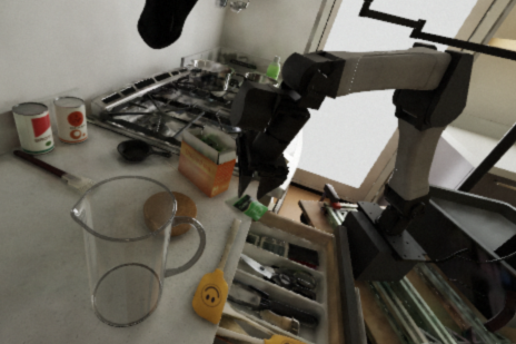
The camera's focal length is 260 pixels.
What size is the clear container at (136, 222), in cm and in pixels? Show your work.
Actual span: about 15.4 cm
Opposite edges: (89, 282), (174, 197)
Span in the image = sqrt((174 - 89)^2 + (282 - 197)^2) = 120 px
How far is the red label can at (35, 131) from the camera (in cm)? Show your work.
Actual span: about 13.2 cm
Opposite edges: (28, 102), (41, 154)
Span in the image = sqrt((41 - 28)^2 + (154 - 102)^2) = 54 px
Depth = focal length * actual span / span in the image = 260 * 13.2 / 54 = 63.6 cm
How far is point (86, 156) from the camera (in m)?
0.695
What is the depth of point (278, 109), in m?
0.392
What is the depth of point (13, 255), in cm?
43.4
